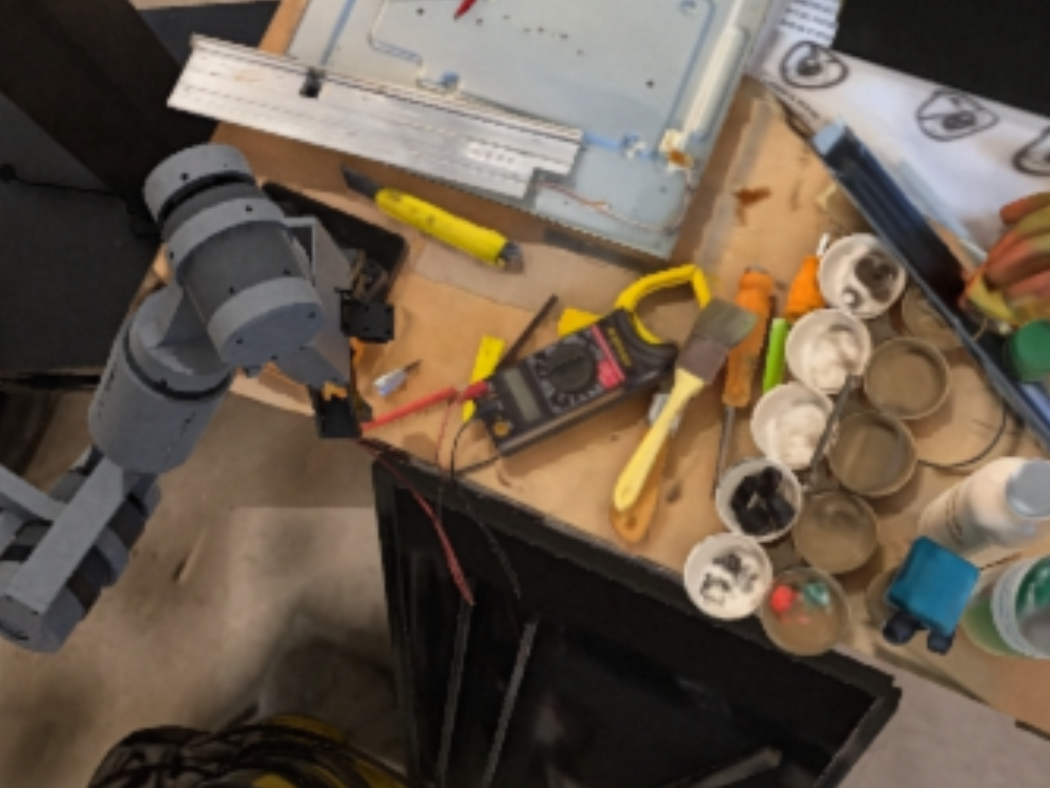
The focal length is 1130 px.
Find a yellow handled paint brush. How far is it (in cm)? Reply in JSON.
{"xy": [733, 323], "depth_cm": 100.5}
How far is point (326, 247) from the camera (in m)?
0.772
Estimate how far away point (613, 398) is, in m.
1.022
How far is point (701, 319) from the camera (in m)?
1.007
